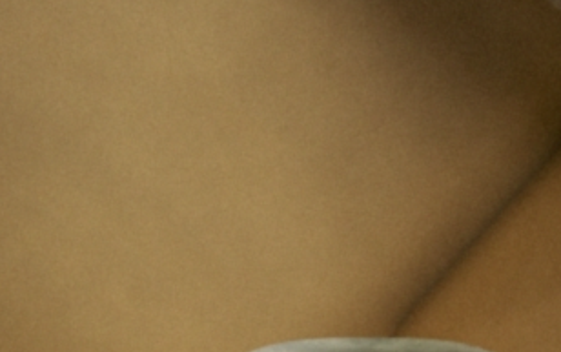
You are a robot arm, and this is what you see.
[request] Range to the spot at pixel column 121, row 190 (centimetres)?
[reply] 54.2 cm
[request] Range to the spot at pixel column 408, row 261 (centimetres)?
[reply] 55.2 cm
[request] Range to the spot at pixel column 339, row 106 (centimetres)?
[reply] 52.3 cm
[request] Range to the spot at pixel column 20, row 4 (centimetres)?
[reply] 51.0 cm
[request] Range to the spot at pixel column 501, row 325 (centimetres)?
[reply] 46.9 cm
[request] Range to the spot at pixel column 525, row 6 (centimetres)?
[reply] 50.3 cm
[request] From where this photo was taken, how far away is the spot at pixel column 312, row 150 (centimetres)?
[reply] 53.2 cm
